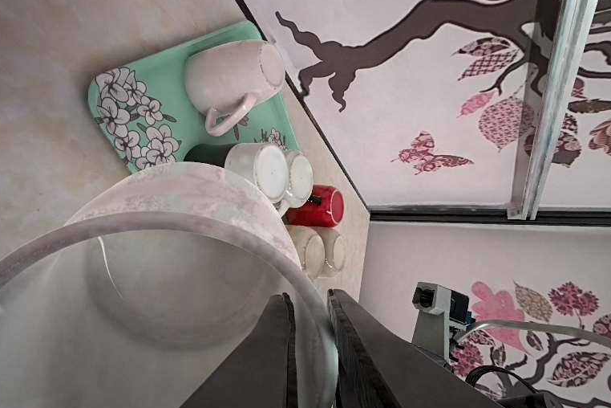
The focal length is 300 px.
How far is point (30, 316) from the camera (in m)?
0.084
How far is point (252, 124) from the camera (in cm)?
47.9
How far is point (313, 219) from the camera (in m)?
0.531
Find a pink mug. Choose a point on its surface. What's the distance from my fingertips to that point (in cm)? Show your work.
Where the fingertips would meet: at (308, 315), depth ~ 9.6 cm
Pink mug: at (233, 66), depth ~ 33.0 cm
Forward = object depth - fingertip depth = 33.0 - 9.6 = 23.4 cm
Right of the fingertips ~ -6.2 cm
Down from the fingertips ~ -18.2 cm
Total distance = sqrt(forward**2 + right**2 + down**2) = sqrt(23.4**2 + (-6.2)**2 + (-18.2)**2) = 30.3 cm
